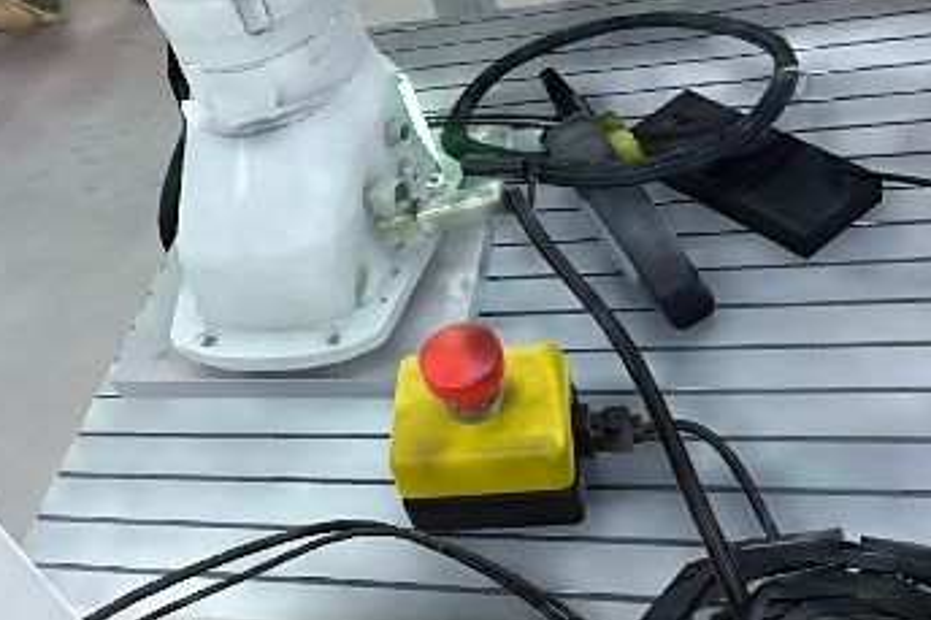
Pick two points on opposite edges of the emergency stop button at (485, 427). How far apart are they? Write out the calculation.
Physical size ≈ 11.9 cm
Edges: (393, 427), (641, 427)
Size in the image = 641 - 393 = 248 px
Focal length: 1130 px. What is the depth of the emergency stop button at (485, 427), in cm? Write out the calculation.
Depth = focal length · physical size / size in the image = 1130 · 11.9 / 248 = 54.2 cm
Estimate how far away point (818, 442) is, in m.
0.549
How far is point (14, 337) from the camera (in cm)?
203.1
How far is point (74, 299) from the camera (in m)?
2.062
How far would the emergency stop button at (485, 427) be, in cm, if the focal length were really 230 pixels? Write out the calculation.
Depth = focal length · physical size / size in the image = 230 · 11.9 / 248 = 11.0 cm
